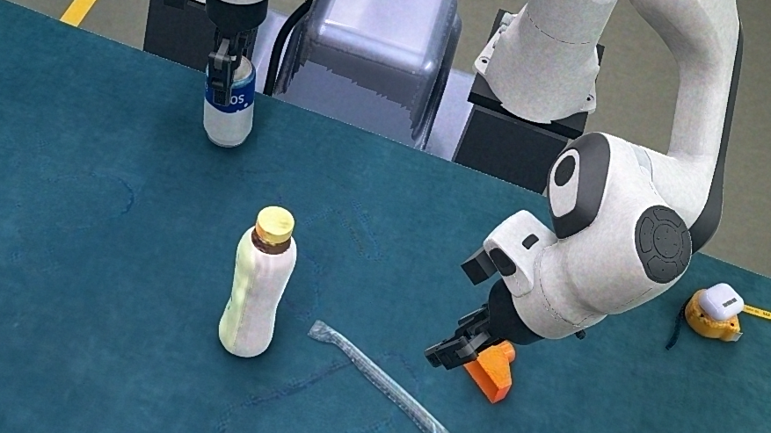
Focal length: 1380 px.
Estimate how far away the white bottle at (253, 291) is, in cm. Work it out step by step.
Physical span ≈ 5.4 cm
Opposite edges: (233, 287), (280, 298)
Apparent span = √((280 − 233)² + (298 − 287)²) = 48 px
Distance from the camera = focal length × physical span / apparent span = 1380 × 5.4 / 48 = 155.3 cm
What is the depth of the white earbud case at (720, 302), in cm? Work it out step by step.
Physical span ≈ 4.6 cm
Opposite edges: (713, 286), (728, 317)
Apparent span = √((728 − 713)² + (317 − 286)²) = 34 px
Distance from the camera = focal length × physical span / apparent span = 1380 × 4.6 / 34 = 186.7 cm
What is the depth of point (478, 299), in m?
1.750
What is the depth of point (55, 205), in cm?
171.4
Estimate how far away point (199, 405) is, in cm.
156.6
